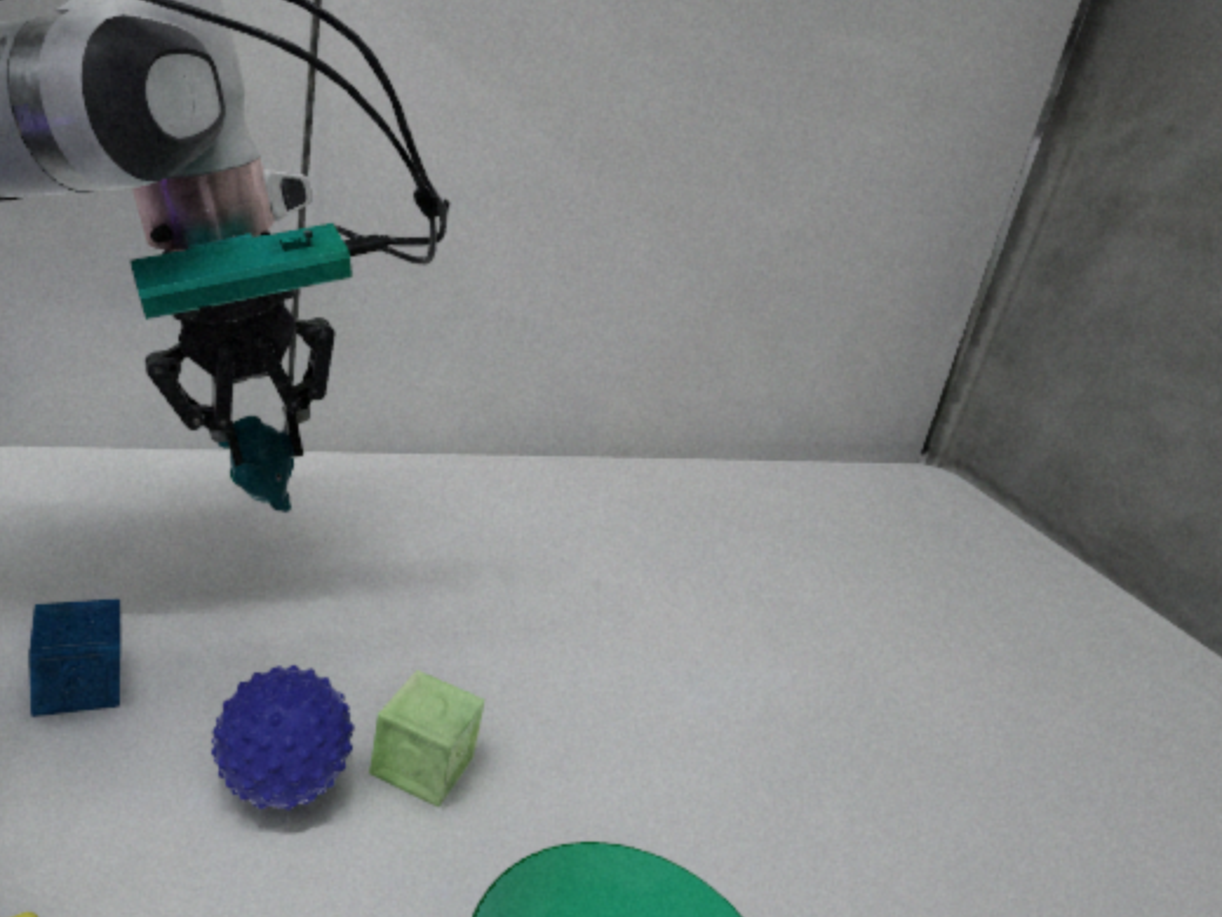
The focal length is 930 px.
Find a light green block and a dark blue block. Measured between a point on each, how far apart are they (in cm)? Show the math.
Light green block: pixel (431, 760), depth: about 59.7 cm
Dark blue block: pixel (66, 645), depth: about 60.8 cm
Difference across the image: about 25.0 cm
Depth difference = 60.8 - 59.7 = 1.1 cm
Distance = sqrt(difference across the image^2 + depth difference^2) = sqrt(25.0^2 + 1.1^2) = 25.0 cm
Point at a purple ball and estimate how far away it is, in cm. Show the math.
Location: (283, 715)
Opposite edges: (223, 711), (344, 763)
Size in pixels = sqrt((344 - 223)^2 + (763 - 711)^2) = 132 px
Physical size: about 8.0 cm
Depth = focal length * physical size / size in pixels = 930 * 8.0 / 132 = 56.4 cm
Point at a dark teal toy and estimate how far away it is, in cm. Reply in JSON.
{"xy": [257, 471], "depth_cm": 69.7}
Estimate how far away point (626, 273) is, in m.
1.040
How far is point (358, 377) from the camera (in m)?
1.002
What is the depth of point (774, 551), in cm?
100.2
